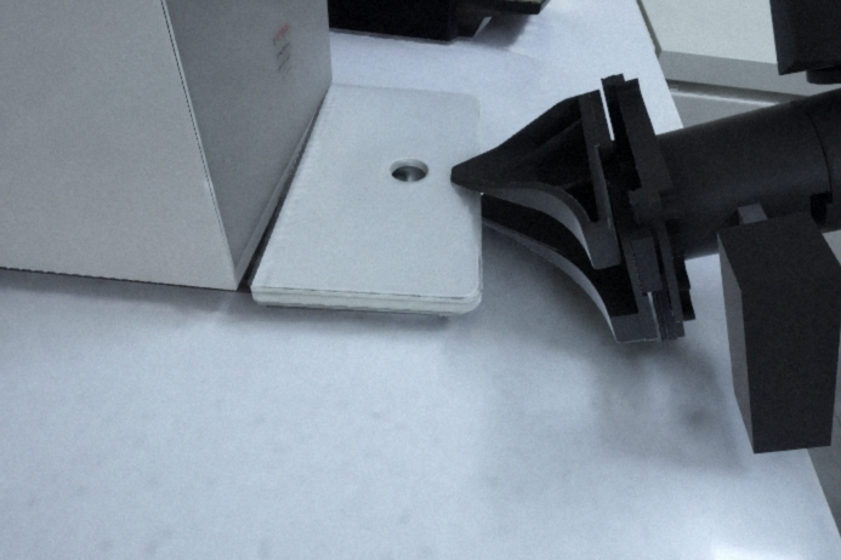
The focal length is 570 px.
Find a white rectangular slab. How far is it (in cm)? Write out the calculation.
Pixel: (346, 218)
Edges: (282, 194), (480, 203)
Size in pixels = sqrt((480 - 282)^2 + (203 - 194)^2) = 198 px
Actual size: about 9.9 cm
Depth = focal length * actual size / size in pixels = 570 * 9.9 / 198 = 28.5 cm
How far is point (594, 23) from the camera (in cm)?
55.7
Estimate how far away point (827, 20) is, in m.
0.200
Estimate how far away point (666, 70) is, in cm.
87.4
